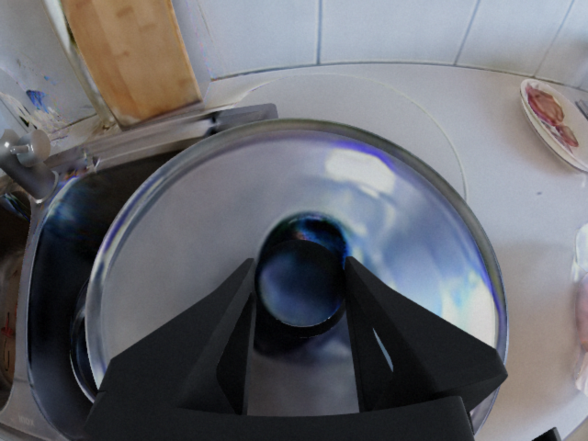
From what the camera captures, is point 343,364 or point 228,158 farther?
point 228,158

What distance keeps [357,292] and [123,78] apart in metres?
0.345

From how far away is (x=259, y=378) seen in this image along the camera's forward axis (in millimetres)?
121

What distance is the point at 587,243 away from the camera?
194 mm

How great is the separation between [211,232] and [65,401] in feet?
1.006

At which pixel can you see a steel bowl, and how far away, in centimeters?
(76, 374), 23.3 centimeters

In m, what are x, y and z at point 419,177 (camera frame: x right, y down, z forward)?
(0.097, -0.033, 0.201)

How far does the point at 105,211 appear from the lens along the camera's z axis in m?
0.356

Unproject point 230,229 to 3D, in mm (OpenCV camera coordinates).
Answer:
(-36, 5, 158)

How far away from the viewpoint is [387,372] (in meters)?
0.088

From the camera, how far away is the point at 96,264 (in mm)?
167

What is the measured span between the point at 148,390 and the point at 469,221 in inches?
8.69

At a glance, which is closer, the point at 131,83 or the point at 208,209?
the point at 208,209

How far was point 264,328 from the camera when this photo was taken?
0.130 metres

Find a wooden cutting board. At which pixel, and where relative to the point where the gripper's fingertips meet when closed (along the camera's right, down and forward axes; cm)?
(134, 89), offset (-19.8, -18.1, 16.2)

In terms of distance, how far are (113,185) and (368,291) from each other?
36.1cm

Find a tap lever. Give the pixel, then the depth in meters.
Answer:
[27,152], 0.208 meters

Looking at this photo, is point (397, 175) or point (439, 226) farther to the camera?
point (397, 175)

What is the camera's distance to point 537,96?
1.086 ft

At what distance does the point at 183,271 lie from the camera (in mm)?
148
